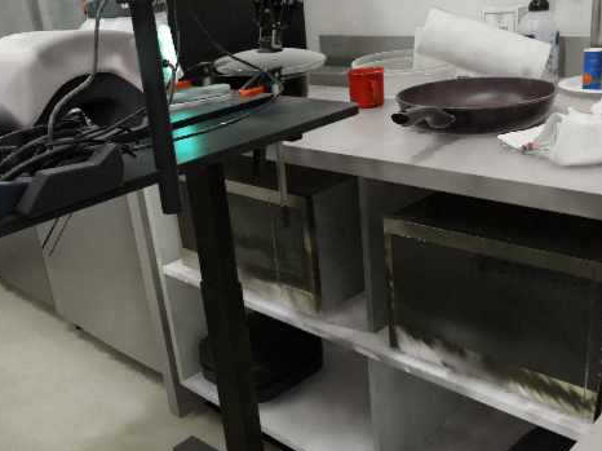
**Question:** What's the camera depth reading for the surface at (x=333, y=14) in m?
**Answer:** 2.25 meters

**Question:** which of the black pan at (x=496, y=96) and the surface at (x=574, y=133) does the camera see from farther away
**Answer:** the black pan at (x=496, y=96)

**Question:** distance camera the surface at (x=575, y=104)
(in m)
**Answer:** 1.47 meters

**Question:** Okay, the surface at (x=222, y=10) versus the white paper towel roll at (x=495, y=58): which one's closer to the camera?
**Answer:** the white paper towel roll at (x=495, y=58)

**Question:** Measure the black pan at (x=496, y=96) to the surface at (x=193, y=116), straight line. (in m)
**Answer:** 0.73 meters

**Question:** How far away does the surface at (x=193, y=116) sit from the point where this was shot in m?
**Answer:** 1.09 meters

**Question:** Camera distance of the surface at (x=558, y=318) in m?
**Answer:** 1.11 meters

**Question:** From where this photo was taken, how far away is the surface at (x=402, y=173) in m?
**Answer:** 1.19 meters

